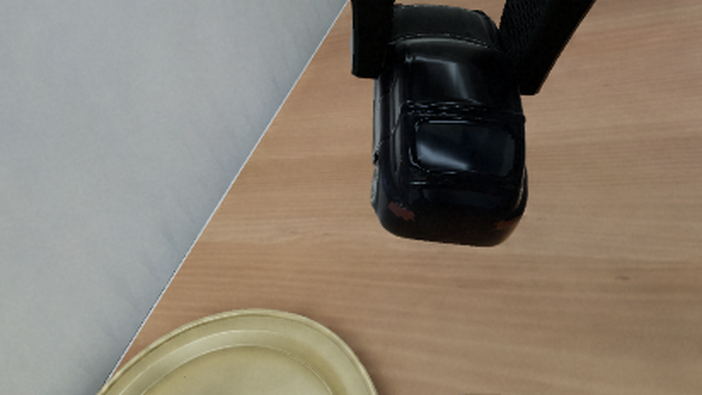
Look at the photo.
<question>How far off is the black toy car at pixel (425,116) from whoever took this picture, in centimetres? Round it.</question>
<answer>12 centimetres</answer>
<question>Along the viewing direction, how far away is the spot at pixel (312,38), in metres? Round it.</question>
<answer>0.57 metres</answer>
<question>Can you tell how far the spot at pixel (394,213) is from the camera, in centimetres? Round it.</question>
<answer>12 centimetres</answer>
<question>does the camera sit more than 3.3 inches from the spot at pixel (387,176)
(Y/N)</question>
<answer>Y</answer>
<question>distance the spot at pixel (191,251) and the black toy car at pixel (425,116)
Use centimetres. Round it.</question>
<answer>32 centimetres</answer>
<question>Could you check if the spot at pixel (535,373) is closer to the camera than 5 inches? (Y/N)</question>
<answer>N</answer>
